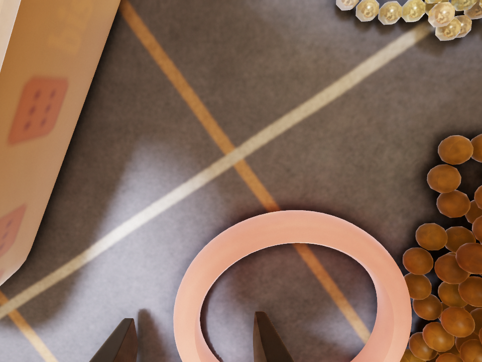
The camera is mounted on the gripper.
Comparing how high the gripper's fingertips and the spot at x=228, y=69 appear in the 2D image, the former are lower.
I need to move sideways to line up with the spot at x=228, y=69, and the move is 1.0 centimeters right.
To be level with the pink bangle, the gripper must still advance 0.6 centimeters.
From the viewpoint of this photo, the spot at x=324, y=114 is 10.4 centimeters away.
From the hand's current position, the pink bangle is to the right.
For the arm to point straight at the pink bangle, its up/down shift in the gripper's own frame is 3.6 centimeters up.
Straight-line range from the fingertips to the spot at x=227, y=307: 1.4 centimeters.
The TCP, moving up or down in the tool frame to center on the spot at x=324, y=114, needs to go 6.2 centimeters up.
